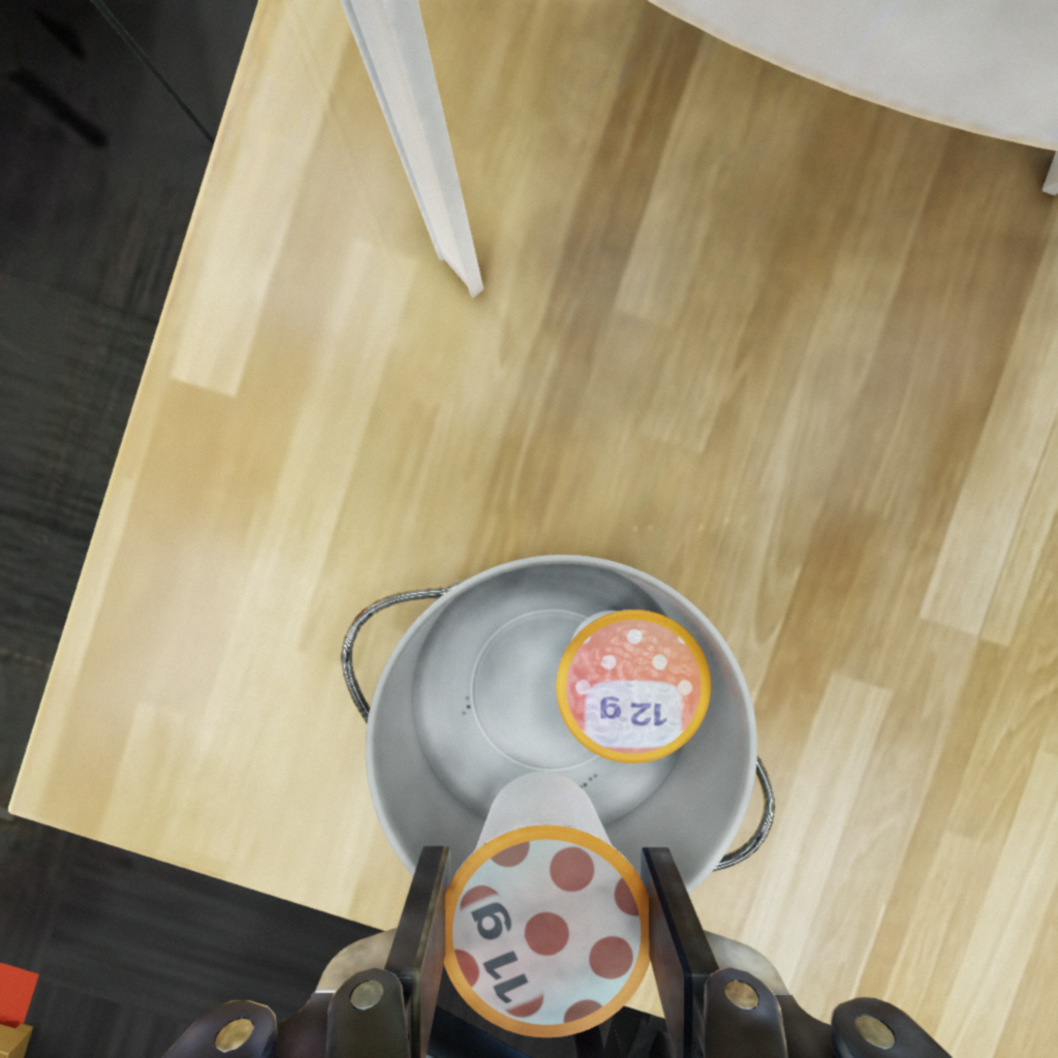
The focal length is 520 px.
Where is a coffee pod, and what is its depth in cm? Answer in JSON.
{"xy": [583, 910], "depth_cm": 12.3}
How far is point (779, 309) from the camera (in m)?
0.214
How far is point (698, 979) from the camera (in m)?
0.094
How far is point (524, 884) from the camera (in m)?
0.122
